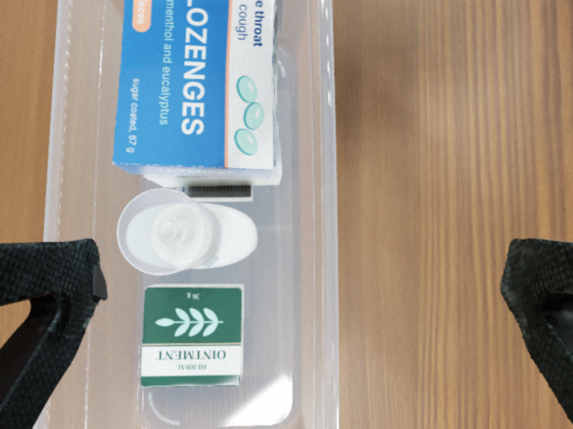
Compute the depth of the white bottle at pixel (x=237, y=233) in camera coordinates. I need it in centimeters.
Answer: 16.5 cm
Quick one: gripper-relative move to the green ointment box at pixel (x=184, y=336), all three components in centimeters?
Answer: 7.0 cm left / 11.0 cm down / 11.7 cm forward
How far is it, along the gripper's heading, from the fingertips to the white box at pixel (x=227, y=194) in centimeters?
Answer: 15.6 cm
Which way should the end effector shift to line up with the white bottle at pixel (x=237, y=233), left or right?
Answer: Left
The gripper needs to line up with the white box at pixel (x=227, y=194); what side-to-side move does that take in centimeters?
Answer: 4.4 cm left
left or right of the gripper, the point at (x=24, y=151)?
Answer: Left
